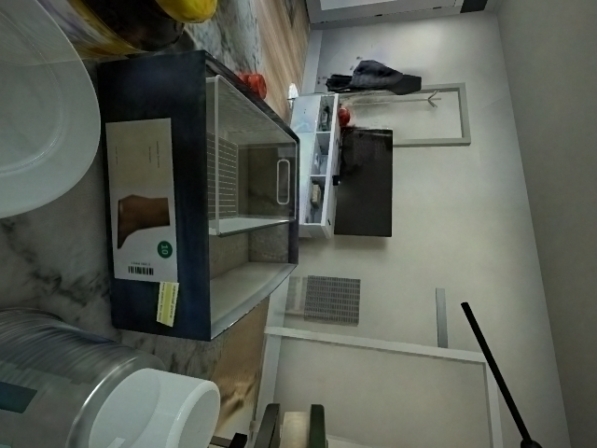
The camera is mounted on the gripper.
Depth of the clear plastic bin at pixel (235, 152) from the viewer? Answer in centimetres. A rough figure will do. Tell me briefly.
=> About 49 cm.
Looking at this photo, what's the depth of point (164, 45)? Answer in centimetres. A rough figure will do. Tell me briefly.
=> 17 cm, roughly.
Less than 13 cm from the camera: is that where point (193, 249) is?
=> Nope.
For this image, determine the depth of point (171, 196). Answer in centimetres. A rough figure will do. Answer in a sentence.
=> It's roughly 24 cm from the lens.
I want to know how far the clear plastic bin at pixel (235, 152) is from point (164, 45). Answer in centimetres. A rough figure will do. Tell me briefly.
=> Just about 33 cm.
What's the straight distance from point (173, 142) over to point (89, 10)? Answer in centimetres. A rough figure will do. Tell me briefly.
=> About 11 cm apart.
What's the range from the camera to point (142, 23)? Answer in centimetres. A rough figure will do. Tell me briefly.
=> Roughly 15 cm from the viewpoint.
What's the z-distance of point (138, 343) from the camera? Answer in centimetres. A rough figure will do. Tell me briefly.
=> Looks like 31 cm.
